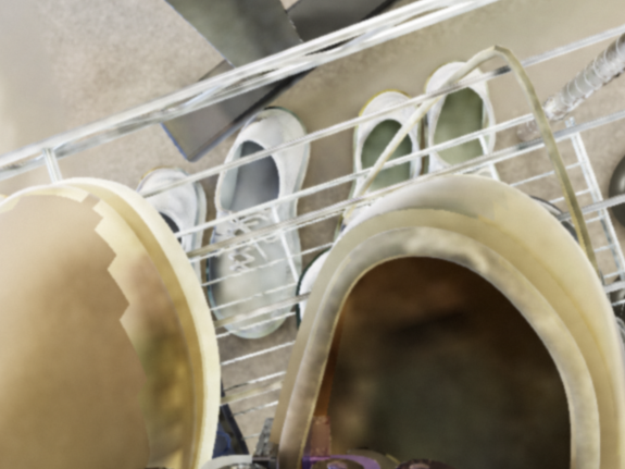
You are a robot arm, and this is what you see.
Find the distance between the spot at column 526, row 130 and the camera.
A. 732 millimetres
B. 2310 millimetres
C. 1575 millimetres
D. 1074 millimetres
A
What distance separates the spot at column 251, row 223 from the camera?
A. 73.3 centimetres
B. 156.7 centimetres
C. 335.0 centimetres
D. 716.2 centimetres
A
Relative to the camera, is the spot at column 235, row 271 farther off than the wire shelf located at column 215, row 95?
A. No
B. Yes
B
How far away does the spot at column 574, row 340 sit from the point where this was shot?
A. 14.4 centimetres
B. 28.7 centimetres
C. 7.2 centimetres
A
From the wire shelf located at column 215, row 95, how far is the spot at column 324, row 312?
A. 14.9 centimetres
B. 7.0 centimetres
A
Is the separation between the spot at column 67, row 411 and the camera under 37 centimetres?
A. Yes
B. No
A
